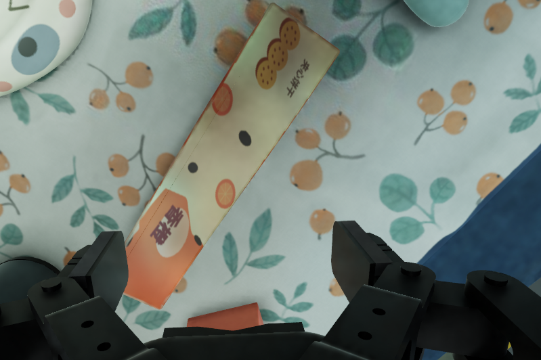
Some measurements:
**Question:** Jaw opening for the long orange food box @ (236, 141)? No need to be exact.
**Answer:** 0.05 metres.

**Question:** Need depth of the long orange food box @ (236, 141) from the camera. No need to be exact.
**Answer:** 0.25 metres.

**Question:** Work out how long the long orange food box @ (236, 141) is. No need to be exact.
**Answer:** 0.21 metres.

